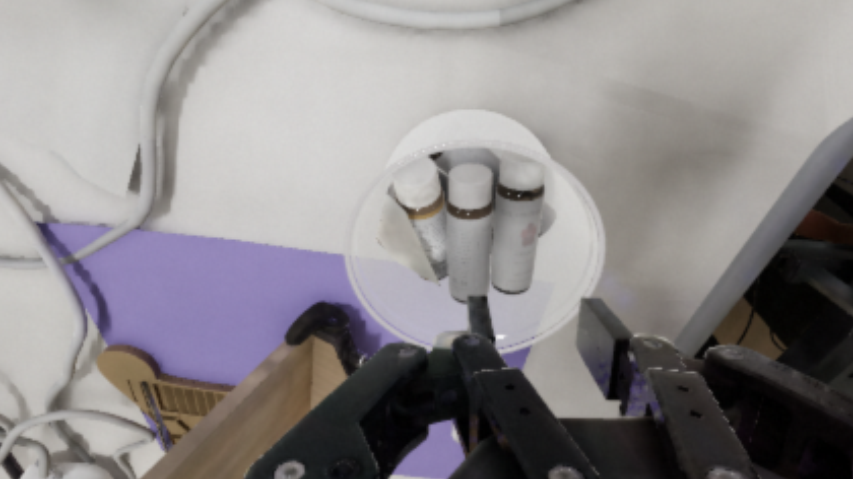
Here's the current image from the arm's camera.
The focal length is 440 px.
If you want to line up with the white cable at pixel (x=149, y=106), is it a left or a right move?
left
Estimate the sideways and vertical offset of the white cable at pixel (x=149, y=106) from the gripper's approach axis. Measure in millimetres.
180 mm left and 79 mm up
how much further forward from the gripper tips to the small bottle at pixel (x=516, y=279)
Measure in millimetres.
about 68 mm
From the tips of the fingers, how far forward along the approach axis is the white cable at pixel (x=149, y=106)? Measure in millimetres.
about 72 mm
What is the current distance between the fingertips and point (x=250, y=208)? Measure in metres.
about 0.190 m
